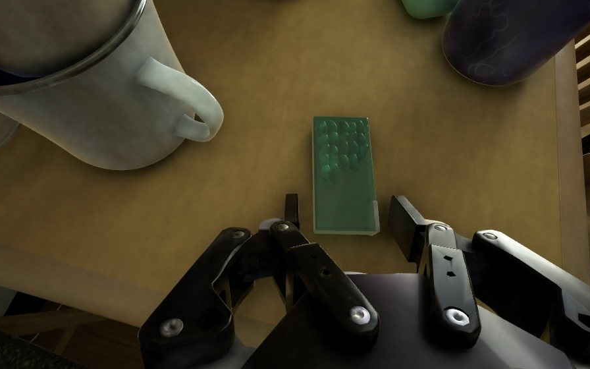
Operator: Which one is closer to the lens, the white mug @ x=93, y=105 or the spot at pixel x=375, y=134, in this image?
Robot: The white mug @ x=93, y=105
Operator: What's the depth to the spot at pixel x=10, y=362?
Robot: Approx. 0.409 meters
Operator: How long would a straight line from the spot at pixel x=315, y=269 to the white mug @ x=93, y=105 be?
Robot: Approx. 0.119 meters
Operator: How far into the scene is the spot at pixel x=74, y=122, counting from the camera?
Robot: Approx. 0.131 meters
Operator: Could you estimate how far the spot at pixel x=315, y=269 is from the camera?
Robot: Approx. 0.089 meters
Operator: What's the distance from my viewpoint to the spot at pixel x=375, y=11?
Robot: Approx. 0.238 meters
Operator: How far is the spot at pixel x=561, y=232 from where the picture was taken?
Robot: Approx. 0.174 meters
